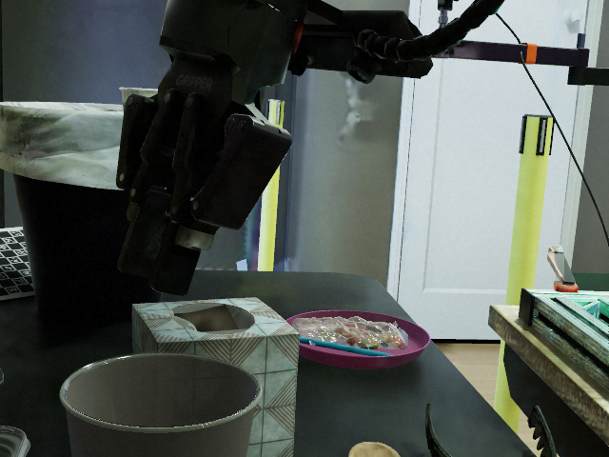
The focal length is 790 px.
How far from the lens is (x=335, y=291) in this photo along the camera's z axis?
126.9 centimetres

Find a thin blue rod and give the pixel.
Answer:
[353, 350]

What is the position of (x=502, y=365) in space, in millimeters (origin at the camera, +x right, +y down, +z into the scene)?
(479, 330, 1916)

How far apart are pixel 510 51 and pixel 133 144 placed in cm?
92.9

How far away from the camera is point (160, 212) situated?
460mm

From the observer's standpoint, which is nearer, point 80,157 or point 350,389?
point 350,389

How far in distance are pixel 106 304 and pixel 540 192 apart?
1.14 m

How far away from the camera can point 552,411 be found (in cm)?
88.2

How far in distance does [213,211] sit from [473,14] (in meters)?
0.16

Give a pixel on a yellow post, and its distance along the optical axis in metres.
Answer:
[525,200], 1.836 metres

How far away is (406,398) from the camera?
0.85 meters

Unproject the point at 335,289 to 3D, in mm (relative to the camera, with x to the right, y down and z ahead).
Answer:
(50, 99, 1281)

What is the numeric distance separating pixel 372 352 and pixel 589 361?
25.7cm

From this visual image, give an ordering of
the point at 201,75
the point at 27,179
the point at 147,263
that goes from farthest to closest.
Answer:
the point at 27,179
the point at 147,263
the point at 201,75

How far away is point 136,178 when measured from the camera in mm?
453

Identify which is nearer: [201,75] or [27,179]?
[201,75]

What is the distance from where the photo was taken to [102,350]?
0.94m

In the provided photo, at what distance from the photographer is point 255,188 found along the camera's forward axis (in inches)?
15.88

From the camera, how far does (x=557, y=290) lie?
97.0 cm
